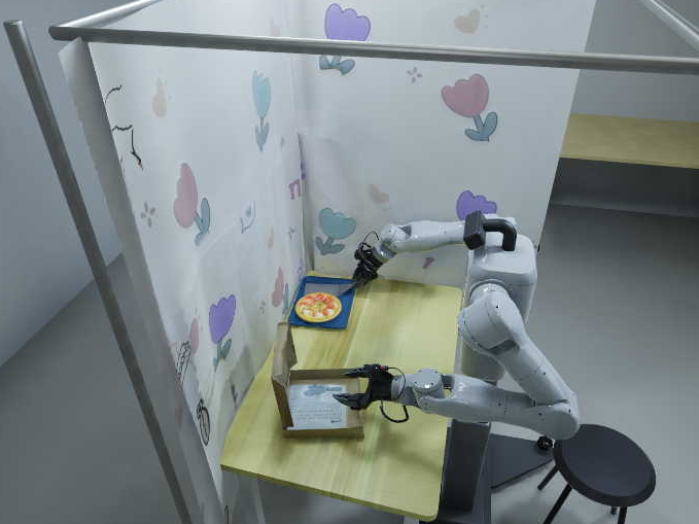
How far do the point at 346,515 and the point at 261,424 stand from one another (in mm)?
791

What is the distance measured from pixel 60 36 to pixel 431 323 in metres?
1.453

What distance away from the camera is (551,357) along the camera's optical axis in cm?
281.3

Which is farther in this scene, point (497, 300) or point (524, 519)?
point (524, 519)

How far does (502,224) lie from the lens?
1331 millimetres

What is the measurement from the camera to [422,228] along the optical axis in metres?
1.897

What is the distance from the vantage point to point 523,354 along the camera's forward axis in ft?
4.039

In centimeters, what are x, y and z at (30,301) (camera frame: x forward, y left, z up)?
(295.7, 174.4, -21.9)

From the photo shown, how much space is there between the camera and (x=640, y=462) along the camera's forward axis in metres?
1.749

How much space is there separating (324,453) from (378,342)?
1.581 feet

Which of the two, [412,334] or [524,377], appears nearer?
[524,377]

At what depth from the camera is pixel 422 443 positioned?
1.498 m

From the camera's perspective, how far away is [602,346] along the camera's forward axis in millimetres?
2880

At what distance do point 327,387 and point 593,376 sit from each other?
5.500 ft

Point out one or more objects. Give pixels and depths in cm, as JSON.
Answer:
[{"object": "blue tray", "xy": [347, 299], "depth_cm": 204.5}, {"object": "stool", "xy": [603, 453], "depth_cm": 177.9}, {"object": "brown cardboard pizza box", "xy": [282, 353], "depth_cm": 144.7}]

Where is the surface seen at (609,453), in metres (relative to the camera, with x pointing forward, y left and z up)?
(1.779, -0.881, -0.649)

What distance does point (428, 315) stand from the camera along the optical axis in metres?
1.964

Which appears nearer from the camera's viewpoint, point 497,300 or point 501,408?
point 497,300
